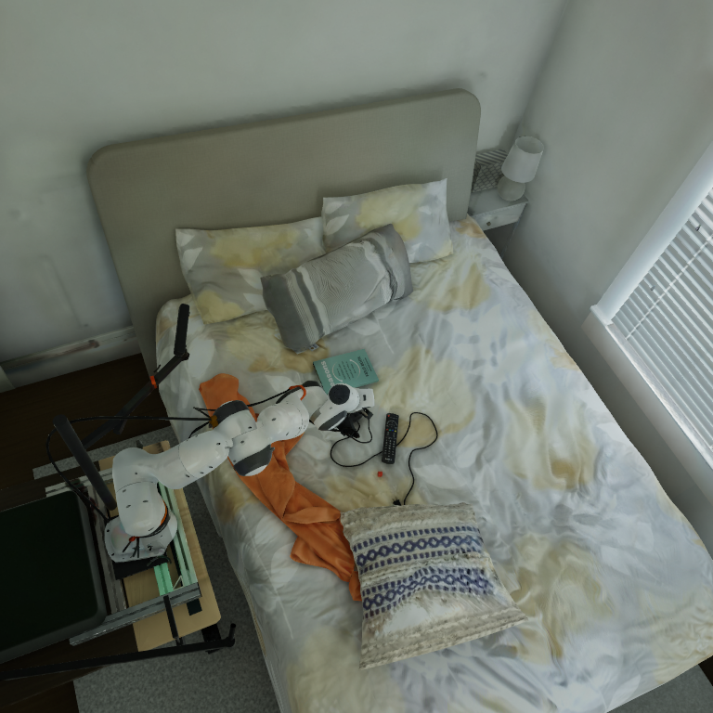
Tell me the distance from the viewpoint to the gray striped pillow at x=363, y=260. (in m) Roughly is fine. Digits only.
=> 2.5
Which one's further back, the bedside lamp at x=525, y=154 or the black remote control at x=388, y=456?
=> bedside lamp
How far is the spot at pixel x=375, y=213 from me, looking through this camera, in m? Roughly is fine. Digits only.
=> 2.6
